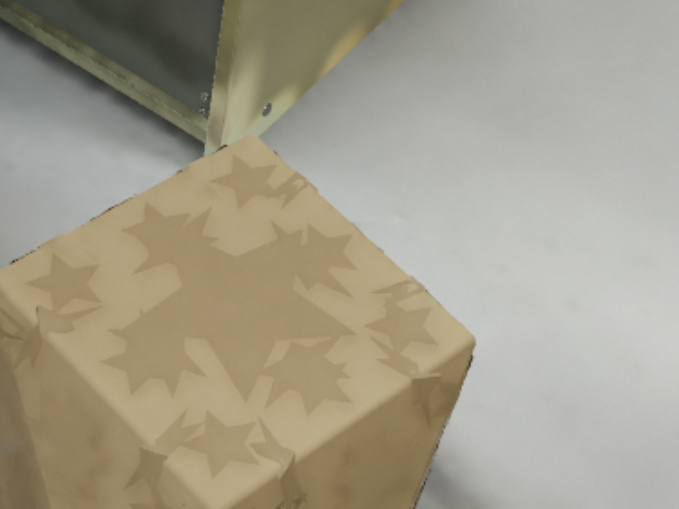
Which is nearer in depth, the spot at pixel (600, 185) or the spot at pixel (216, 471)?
the spot at pixel (216, 471)
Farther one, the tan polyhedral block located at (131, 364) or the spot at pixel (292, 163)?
the spot at pixel (292, 163)
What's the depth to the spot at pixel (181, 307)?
36.4 inches
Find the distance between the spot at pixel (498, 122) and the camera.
51.2 inches
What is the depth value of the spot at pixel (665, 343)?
47.0 inches
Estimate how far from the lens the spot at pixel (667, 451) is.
44.8 inches
